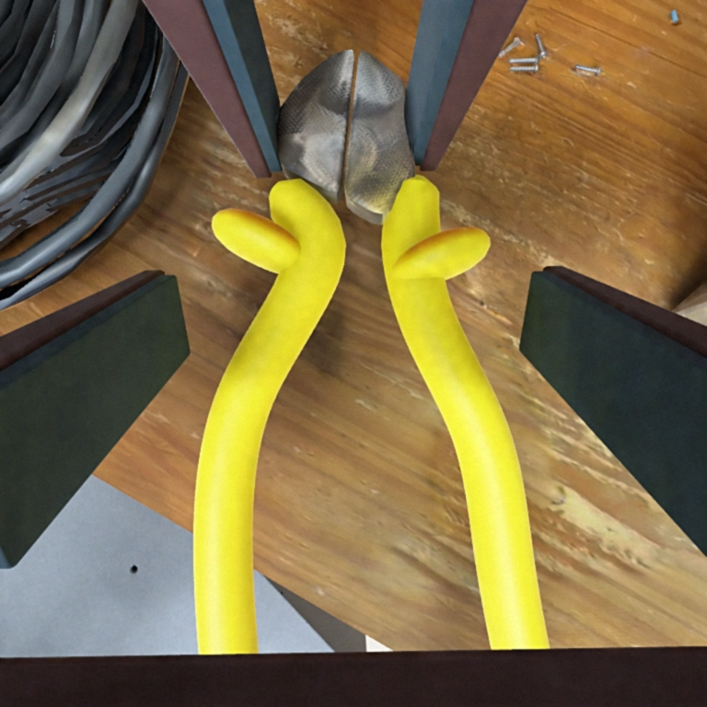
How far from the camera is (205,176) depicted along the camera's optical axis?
0.252 metres

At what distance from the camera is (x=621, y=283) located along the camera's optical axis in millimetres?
251

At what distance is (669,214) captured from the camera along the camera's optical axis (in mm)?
254

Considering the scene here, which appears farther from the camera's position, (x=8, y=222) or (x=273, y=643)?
(x=273, y=643)

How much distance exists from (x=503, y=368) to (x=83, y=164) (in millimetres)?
256

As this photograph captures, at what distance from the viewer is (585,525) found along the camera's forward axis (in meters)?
0.242

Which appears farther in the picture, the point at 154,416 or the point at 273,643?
the point at 273,643

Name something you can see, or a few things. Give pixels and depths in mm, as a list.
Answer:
- yellow-handled side cutters (298,302): 97 mm

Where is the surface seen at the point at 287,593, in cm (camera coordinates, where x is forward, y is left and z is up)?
(63.8, 10.0, -36.4)

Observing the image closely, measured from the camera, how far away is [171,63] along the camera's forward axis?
0.683 feet

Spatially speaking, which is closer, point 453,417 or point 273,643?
point 453,417

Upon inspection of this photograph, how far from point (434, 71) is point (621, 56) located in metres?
0.273

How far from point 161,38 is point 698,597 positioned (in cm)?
44.2

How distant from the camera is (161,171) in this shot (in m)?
0.252

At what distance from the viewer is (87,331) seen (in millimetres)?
61

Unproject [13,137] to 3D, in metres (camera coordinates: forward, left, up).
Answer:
(0.167, 0.135, 0.086)

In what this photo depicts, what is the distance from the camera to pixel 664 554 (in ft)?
0.794
